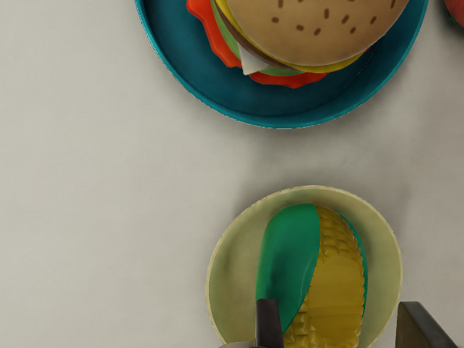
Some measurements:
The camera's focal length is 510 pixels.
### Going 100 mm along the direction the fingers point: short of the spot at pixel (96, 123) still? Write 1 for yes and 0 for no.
0

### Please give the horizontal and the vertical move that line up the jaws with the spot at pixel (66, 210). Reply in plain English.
Centering the claw on the spot at pixel (66, 210) means moving it 107 mm to the left and 27 mm up.

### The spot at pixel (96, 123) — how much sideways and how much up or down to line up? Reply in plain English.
In the wrist camera view, aligning the jaws with the spot at pixel (96, 123) takes a move of 93 mm to the left and 64 mm up.

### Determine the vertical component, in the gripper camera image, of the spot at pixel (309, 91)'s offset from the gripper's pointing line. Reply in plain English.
On the wrist cam picture, the spot at pixel (309, 91) is away from where the fingers aim, vertically, by 77 mm up.

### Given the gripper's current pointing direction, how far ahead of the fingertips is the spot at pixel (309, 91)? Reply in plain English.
For the fingertips to be even with the spot at pixel (309, 91), the arm must advance 70 mm.

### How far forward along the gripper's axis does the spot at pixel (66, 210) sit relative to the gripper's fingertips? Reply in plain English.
The along-axis distance from the fingertips to the spot at pixel (66, 210) works out to 52 mm.

